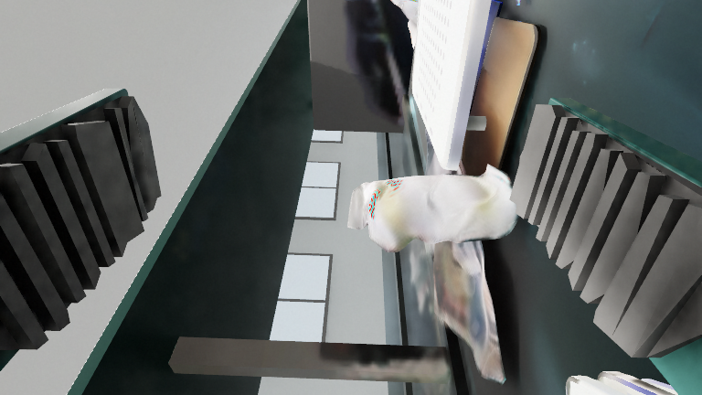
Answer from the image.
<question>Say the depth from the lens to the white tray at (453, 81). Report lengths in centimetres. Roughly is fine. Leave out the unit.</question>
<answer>14</answer>
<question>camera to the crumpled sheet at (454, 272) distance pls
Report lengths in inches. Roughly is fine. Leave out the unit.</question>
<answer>27</answer>
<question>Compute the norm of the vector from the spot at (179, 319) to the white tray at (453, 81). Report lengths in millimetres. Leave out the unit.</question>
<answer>773</answer>
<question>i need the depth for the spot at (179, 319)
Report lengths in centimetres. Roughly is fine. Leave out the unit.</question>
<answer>74</answer>
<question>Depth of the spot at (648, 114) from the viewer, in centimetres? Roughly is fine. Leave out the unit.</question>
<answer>27</answer>
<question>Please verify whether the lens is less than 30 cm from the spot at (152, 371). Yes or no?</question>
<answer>no</answer>
